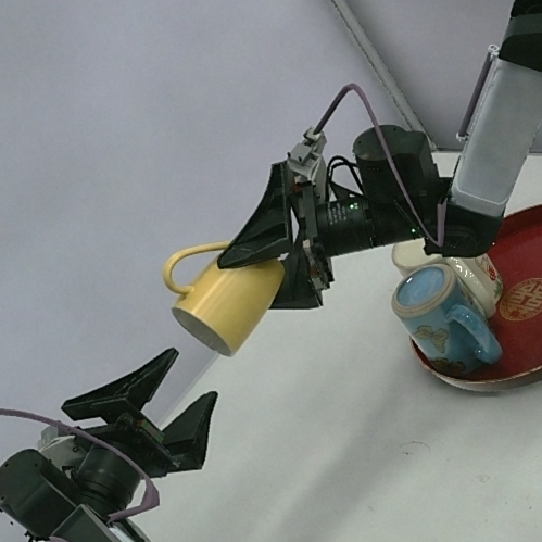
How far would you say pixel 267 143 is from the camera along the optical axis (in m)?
1.558

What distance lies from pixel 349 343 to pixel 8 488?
24.45 inches

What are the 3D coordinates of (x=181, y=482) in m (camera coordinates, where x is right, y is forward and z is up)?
(-0.123, 1.352, -0.292)

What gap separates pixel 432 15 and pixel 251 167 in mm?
356

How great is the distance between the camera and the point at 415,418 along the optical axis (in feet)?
3.837

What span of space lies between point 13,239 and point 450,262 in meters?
0.590

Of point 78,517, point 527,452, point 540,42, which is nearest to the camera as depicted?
point 78,517

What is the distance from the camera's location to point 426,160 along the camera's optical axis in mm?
945

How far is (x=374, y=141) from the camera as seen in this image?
0.952 metres

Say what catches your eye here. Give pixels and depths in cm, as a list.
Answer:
- blue mug [453,313]: 110.4 cm

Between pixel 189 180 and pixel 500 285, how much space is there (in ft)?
1.661

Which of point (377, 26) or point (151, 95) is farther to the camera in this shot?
point (377, 26)

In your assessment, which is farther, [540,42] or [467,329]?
[467,329]

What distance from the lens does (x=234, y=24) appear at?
1.500 m

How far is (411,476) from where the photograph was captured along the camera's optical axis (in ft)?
3.625

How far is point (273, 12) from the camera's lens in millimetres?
1536

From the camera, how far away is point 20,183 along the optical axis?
1344 millimetres

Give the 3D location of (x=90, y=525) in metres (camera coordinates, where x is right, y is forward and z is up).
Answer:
(-0.113, 0.615, -0.159)
